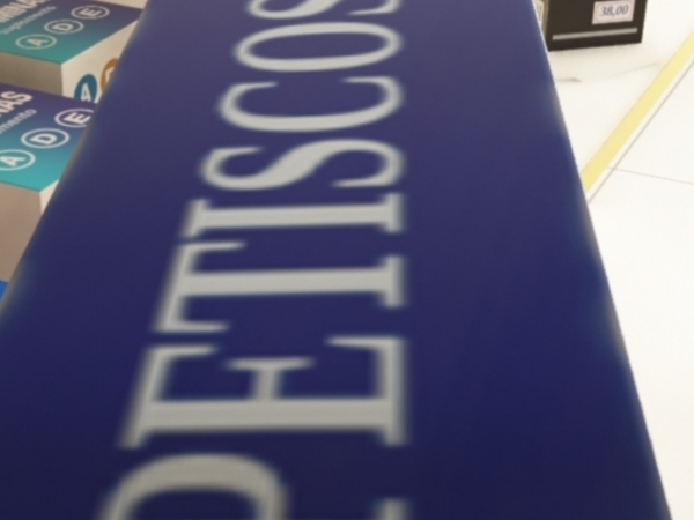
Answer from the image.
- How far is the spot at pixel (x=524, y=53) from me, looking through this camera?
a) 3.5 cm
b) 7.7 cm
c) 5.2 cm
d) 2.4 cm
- b)
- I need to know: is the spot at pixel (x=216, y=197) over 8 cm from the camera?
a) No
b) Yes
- a)
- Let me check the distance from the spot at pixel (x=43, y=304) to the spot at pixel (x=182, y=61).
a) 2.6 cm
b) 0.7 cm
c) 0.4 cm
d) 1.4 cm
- a)
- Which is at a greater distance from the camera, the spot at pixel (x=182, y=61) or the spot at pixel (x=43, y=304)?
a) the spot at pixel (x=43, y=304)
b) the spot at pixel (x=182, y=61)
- b)
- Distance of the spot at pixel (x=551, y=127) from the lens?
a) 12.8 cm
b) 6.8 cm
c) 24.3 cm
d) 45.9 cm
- b)
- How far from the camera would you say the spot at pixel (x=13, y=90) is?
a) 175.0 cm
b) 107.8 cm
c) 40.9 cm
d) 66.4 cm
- c)
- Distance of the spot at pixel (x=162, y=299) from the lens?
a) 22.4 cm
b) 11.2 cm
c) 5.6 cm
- c)
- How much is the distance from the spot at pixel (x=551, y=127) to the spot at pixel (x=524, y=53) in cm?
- 1.0 cm.
